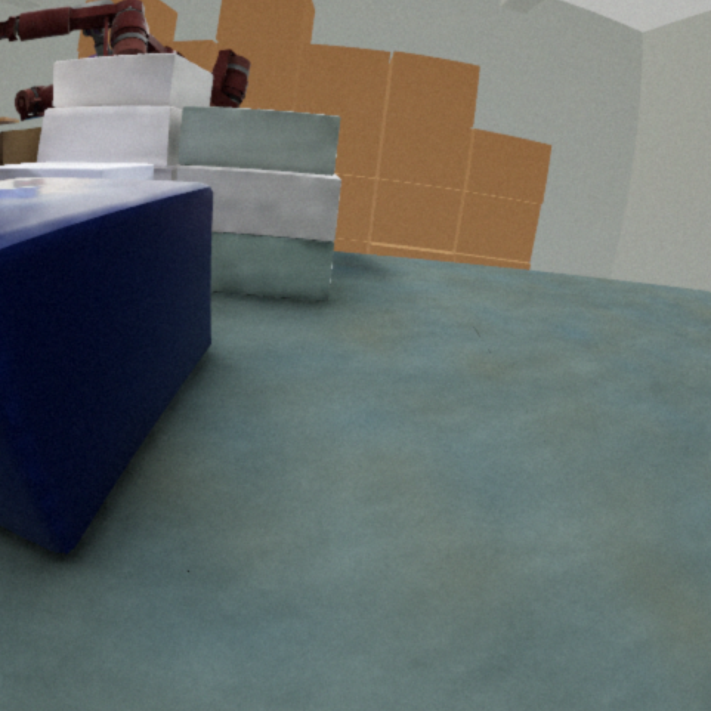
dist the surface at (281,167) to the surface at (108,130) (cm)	22.3
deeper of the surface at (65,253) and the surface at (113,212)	surface at (113,212)
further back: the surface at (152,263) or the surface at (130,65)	surface at (130,65)
